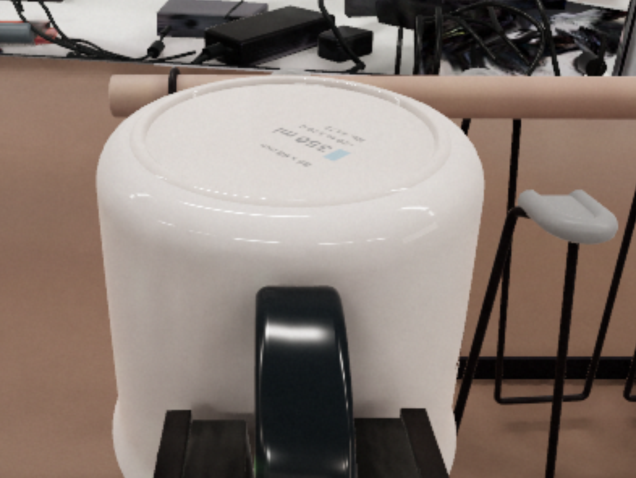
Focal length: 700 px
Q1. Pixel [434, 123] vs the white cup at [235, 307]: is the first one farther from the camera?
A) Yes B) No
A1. A

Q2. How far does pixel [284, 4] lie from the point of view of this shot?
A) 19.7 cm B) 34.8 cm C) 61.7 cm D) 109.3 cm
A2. D

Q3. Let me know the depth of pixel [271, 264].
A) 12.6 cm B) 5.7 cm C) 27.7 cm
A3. A

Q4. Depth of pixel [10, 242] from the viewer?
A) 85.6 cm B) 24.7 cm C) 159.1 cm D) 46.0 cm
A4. D

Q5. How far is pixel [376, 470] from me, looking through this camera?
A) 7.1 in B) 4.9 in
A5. B

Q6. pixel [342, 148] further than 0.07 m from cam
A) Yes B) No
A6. A

